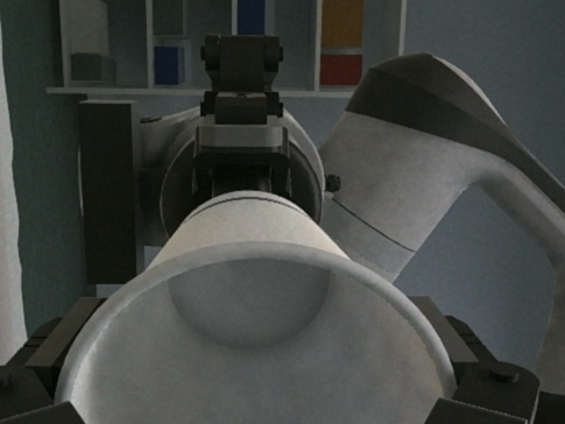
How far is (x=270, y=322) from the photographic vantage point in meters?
0.19

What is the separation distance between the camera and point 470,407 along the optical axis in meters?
0.09

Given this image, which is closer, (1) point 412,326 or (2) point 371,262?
(1) point 412,326

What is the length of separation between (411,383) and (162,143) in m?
0.23

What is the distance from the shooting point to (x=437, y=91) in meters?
0.38

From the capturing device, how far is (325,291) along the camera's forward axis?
0.19m

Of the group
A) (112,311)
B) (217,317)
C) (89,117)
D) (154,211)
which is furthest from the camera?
(154,211)

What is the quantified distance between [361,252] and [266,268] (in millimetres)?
217

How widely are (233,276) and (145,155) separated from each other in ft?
0.52

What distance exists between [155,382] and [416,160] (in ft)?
0.86

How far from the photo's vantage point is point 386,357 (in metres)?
0.14

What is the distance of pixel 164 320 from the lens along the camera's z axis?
0.582 feet

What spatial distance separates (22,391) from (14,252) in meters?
0.68

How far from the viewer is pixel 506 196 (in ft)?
1.32

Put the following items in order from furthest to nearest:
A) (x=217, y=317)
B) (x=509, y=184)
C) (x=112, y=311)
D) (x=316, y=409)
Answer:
1. (x=509, y=184)
2. (x=217, y=317)
3. (x=316, y=409)
4. (x=112, y=311)

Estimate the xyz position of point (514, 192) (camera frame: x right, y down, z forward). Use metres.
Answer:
(0.147, -0.012, 0.399)

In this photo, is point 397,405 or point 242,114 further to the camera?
point 242,114

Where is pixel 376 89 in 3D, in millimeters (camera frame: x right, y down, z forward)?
(60, -78, 395)

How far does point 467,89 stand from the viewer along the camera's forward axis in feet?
1.26

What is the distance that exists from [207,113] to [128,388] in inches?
3.56

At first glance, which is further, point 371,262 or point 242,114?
point 371,262

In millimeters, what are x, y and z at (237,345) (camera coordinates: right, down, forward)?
(-14, 41, 193)

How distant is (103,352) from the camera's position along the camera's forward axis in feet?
0.42
